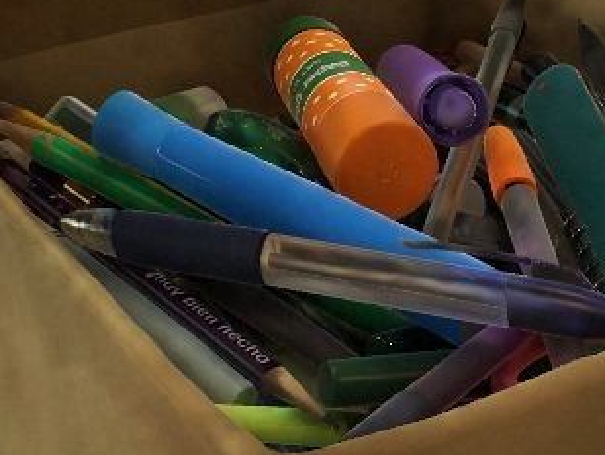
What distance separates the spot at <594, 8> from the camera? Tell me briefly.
37.0 cm.
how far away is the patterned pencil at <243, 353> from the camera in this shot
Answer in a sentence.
It's roughly 26.9 cm from the lens.
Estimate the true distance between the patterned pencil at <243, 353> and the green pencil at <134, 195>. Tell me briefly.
Best guess: 6.2 cm.
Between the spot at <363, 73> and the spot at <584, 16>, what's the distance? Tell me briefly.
About 8.2 cm.
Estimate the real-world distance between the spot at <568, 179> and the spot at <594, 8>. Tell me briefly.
8.3 cm or so.
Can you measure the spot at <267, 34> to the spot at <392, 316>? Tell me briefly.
Straight line: 14.9 cm.
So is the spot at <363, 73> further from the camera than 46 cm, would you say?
No
